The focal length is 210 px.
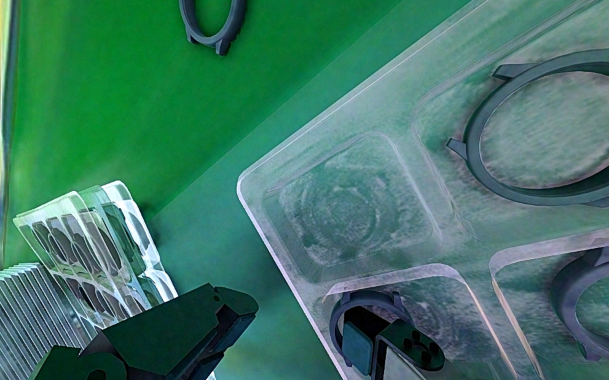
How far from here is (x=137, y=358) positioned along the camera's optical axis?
0.058 meters

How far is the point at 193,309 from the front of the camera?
8.8cm

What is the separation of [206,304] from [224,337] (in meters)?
0.027

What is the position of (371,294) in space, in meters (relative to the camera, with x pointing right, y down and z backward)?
(0.039, 0.062, -0.120)

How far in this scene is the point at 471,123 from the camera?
8.1cm

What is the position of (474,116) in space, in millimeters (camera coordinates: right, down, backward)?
(65, -28, -81)

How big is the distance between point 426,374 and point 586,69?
12.5cm

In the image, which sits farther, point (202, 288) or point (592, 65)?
point (202, 288)

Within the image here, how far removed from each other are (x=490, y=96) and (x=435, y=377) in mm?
114

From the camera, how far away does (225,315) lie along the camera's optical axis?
0.109m

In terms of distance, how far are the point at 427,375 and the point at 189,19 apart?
239mm

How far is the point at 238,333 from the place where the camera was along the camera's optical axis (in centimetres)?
11.6

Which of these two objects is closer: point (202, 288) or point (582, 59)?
point (582, 59)

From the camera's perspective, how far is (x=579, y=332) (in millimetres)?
84

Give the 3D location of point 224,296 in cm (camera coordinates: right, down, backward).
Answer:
(-4.6, 6.0, -11.4)

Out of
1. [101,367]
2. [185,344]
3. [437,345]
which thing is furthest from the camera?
[437,345]

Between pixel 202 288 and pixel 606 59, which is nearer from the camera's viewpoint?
pixel 606 59

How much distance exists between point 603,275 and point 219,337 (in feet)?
0.536

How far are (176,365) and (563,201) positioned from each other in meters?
0.144

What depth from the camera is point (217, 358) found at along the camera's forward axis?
11.8 cm

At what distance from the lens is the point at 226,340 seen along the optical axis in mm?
108

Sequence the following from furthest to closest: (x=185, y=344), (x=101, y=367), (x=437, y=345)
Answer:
(x=437, y=345), (x=185, y=344), (x=101, y=367)

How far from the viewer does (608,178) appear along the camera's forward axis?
0.233 feet
